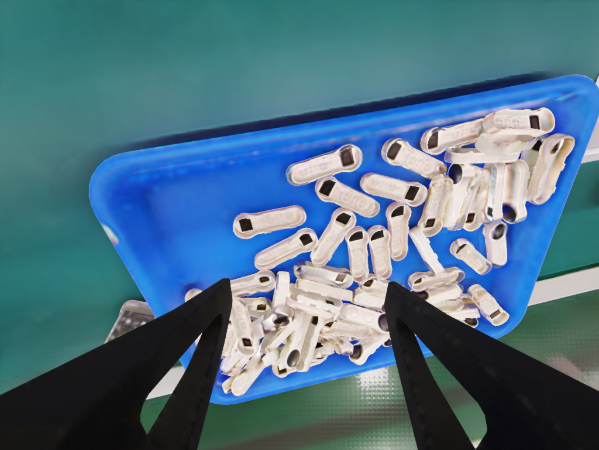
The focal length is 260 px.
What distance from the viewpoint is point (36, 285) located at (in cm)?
20.4

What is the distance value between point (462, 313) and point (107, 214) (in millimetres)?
315

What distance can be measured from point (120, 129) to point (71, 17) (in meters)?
0.06

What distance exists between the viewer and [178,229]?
0.643 ft

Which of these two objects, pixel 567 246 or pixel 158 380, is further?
pixel 567 246

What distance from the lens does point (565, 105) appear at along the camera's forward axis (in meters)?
0.18

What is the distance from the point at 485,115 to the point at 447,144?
0.098 ft

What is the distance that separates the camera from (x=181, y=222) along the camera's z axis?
0.19 m

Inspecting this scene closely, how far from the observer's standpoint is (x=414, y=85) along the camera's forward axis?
0.581 feet

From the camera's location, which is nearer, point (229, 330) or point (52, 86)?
point (52, 86)

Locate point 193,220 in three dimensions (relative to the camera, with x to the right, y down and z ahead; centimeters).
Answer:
(-7.8, -0.4, 19.4)

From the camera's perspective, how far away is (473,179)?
0.19 metres

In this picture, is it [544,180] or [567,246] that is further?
[567,246]

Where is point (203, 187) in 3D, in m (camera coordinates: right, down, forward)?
(-0.067, -0.026, 0.185)

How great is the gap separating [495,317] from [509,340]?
0.12 metres

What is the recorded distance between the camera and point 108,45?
0.14 meters

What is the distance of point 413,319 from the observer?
8.8cm
